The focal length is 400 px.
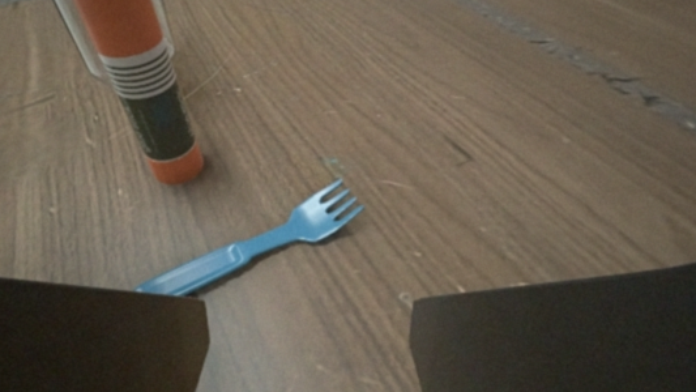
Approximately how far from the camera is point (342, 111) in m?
0.250

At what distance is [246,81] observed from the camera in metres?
0.269

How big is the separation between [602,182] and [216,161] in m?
0.204

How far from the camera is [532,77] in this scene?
10.99 inches

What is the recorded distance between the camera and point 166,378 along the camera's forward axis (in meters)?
0.062

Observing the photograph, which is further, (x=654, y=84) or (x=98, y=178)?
(x=654, y=84)

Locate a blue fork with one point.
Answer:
[205, 268]

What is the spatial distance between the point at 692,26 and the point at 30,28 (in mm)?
539

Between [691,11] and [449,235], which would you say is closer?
[449,235]

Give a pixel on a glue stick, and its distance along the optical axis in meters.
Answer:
(153, 124), 0.175 meters

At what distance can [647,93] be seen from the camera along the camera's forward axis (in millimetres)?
270

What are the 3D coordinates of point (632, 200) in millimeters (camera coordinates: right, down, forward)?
(138, 1, 211)

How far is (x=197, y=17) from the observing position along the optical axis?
329 mm

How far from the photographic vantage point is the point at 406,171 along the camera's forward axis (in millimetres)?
219

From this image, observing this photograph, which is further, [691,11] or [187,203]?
[691,11]

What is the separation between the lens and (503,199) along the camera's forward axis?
0.685ft

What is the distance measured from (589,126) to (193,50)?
0.898 feet

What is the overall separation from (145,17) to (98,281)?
0.113m

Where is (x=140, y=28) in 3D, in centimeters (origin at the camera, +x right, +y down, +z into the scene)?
(-8.0, -6.5, 14.4)
